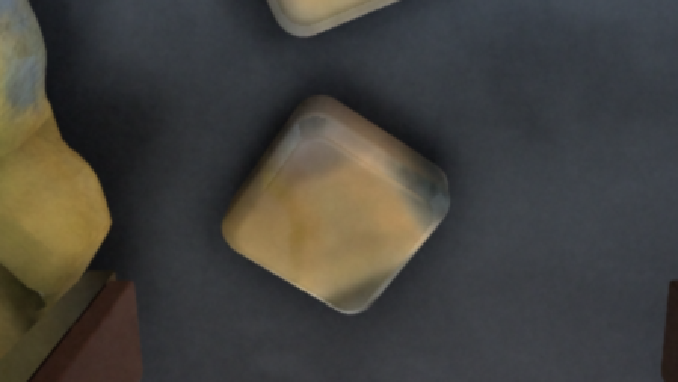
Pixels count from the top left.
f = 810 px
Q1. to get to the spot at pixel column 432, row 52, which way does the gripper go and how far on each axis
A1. I'd say 0.6 centimeters right, 3.1 centimeters up and 4.7 centimeters forward.

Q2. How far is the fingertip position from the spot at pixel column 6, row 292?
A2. It's 7.2 centimeters.

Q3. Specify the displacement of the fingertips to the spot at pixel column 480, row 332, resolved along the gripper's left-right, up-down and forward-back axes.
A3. Head 1.7 centimeters right, 3.1 centimeters down and 5.4 centimeters forward.

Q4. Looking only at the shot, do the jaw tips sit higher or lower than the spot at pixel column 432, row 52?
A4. The jaw tips are lower in the shot.

